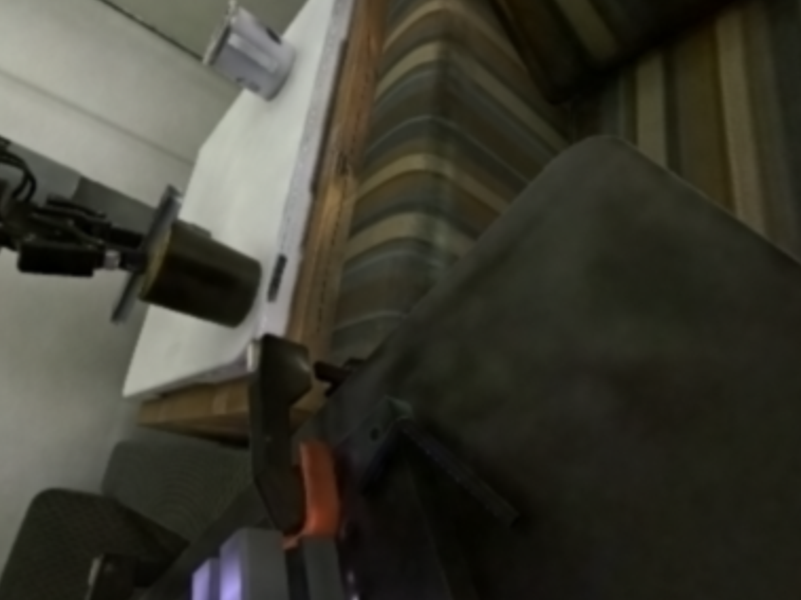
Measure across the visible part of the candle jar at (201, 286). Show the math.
Physical size ≈ 8.2 cm
Edges: (188, 314), (222, 243)
Size in the image = √((222 - 188)² + (314 - 243)²) = 79 px
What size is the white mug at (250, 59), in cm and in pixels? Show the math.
Physical size ≈ 8.6 cm
Edges: (235, 82), (270, 29)
Size in the image = √((270 - 235)² + (82 - 29)²) = 64 px
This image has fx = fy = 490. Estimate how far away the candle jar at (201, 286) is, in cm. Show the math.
Depth = focal length · physical size / size in the image = 490 · 8.2 / 79 = 50.9 cm
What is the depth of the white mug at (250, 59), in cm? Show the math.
Depth = focal length · physical size / size in the image = 490 · 8.6 / 64 = 65.8 cm
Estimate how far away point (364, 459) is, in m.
0.187
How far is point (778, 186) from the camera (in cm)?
37.1
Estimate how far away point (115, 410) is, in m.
1.148
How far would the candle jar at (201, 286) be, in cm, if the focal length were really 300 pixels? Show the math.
Depth = focal length · physical size / size in the image = 300 · 8.2 / 79 = 31.1 cm
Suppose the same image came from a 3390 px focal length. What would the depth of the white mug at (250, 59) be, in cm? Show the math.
Depth = focal length · physical size / size in the image = 3390 · 8.6 / 64 = 455.5 cm
